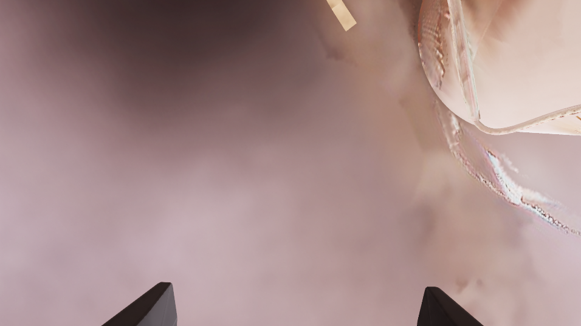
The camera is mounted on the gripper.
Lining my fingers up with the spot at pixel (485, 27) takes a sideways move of 15.8 centimeters right.
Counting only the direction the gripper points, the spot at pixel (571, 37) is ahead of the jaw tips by 25.4 centimeters.
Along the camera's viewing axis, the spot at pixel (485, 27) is 42.3 centimeters out.
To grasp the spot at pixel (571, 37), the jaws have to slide right.
